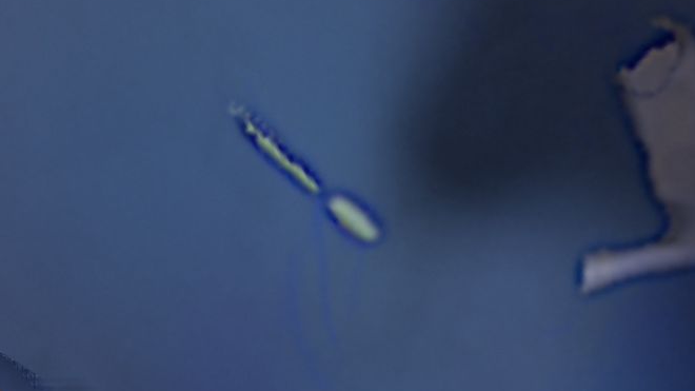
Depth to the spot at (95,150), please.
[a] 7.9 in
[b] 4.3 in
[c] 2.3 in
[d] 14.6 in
a
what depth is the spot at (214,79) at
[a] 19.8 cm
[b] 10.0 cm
a
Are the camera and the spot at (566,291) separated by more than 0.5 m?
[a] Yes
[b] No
b
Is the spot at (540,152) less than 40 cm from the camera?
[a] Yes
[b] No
a
